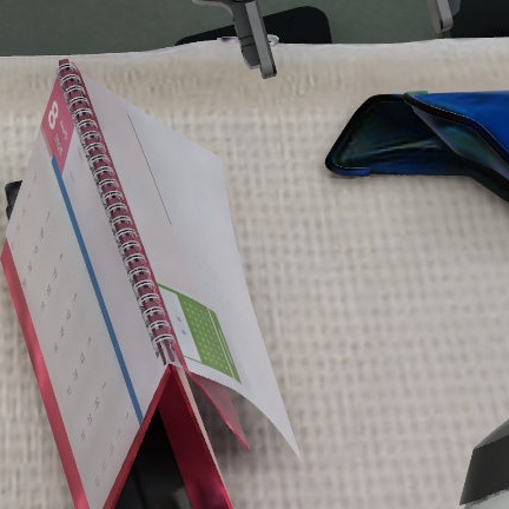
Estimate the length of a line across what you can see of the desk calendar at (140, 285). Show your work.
True span ≈ 13.3 cm
Endpoints: (17, 318), (240, 259)
Span in pixels = √((240 − 17)² + (318 − 259)²) = 231 px
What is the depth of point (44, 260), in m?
1.01
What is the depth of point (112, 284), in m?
0.92
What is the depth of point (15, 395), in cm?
102.4
